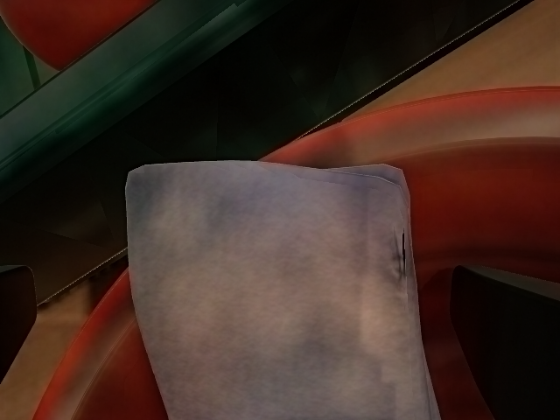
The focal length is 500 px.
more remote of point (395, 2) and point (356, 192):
point (395, 2)
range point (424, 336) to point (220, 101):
0.074 m
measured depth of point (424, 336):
0.118 m
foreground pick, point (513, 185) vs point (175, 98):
point (513, 185)
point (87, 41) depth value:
0.138 m
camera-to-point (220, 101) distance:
0.121 m
